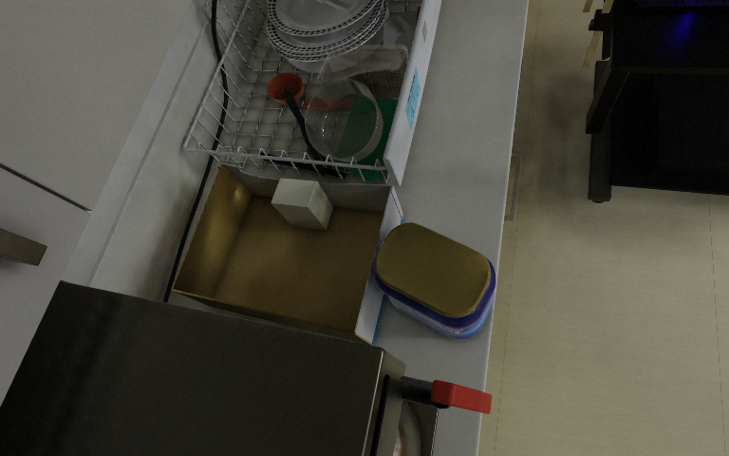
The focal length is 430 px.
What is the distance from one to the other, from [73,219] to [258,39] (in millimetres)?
875

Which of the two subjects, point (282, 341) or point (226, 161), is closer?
point (282, 341)

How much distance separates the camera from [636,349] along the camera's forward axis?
1.356 meters

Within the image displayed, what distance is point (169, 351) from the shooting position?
305 mm

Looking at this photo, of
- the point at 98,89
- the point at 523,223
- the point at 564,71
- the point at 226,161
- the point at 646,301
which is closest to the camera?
the point at 98,89

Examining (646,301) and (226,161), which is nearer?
(226,161)

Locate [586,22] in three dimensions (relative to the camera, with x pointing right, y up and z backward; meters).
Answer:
(0.970, 0.899, -1.870)

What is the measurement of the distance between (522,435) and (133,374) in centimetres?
134.0

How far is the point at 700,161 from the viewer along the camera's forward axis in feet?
4.381

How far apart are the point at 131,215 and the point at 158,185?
79mm

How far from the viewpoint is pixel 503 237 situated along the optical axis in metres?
1.591

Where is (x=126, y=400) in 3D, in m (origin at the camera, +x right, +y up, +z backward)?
(-0.166, -0.120, -0.299)

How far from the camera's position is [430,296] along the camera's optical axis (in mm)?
561

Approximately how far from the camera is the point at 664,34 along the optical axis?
3.070ft

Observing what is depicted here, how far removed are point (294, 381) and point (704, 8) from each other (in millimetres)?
1174

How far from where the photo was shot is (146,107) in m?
0.770

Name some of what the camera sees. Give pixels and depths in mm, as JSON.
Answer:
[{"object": "open box", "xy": [298, 264], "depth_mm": 791}, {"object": "small white block", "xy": [299, 205], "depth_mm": 719}, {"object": "lidded container", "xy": [420, 255], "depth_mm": 587}, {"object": "clear plastic container", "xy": [391, 46], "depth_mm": 819}, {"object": "white plate", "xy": [375, 29], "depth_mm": 869}]

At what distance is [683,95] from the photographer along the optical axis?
142.7 centimetres
